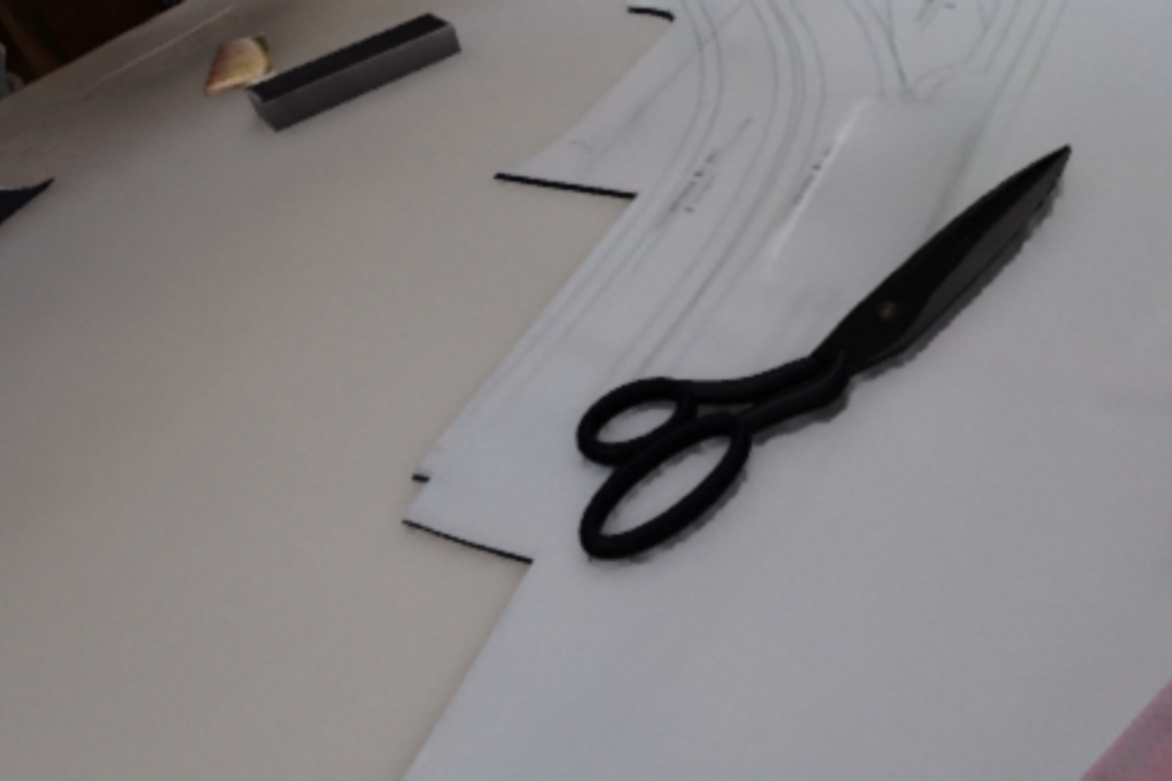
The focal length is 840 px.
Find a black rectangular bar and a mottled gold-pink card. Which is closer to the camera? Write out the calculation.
Black rectangular bar: at (343, 69), depth: about 61.5 cm
Mottled gold-pink card: at (240, 63), depth: about 70.3 cm
Depths: 61.5 < 70.3
Answer: black rectangular bar
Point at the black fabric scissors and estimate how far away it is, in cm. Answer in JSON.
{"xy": [788, 389], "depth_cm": 33.1}
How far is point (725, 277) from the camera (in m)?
0.406
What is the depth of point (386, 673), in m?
0.291
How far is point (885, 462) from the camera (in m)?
0.315
